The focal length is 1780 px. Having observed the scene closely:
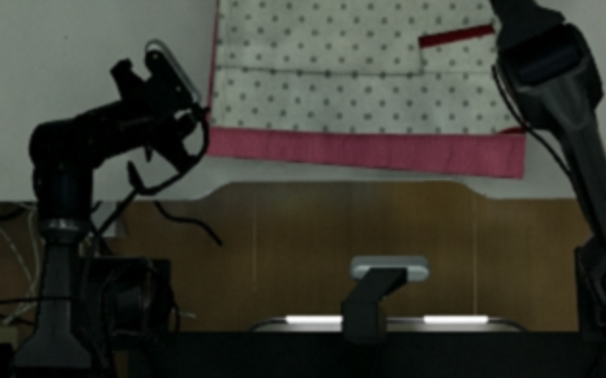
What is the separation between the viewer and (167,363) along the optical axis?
2.272 metres

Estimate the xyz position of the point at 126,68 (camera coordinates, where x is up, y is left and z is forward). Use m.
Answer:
(0.136, 0.200, 2.008)

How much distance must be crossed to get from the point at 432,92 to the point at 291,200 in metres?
0.872

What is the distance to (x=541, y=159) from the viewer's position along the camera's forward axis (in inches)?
94.87

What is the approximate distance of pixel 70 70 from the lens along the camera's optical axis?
2.474 m

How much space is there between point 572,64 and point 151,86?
18.06 inches

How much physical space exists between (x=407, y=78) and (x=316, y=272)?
875 millimetres

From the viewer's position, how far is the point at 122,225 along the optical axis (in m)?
3.172

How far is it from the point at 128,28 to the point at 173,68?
55.5cm

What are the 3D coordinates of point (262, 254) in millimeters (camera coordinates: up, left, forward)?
(-117, 72, 3175)

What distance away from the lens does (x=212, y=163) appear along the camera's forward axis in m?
2.444

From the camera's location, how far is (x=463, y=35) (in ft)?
7.706

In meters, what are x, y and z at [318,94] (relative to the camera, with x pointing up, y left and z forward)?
(0.126, -0.021, 2.355)

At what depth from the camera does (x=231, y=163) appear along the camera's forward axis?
244.2 centimetres

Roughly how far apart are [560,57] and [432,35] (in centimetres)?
44.5

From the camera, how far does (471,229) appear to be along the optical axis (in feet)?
10.339

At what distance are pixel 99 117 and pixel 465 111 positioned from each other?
612 millimetres

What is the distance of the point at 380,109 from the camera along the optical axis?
2.347 metres
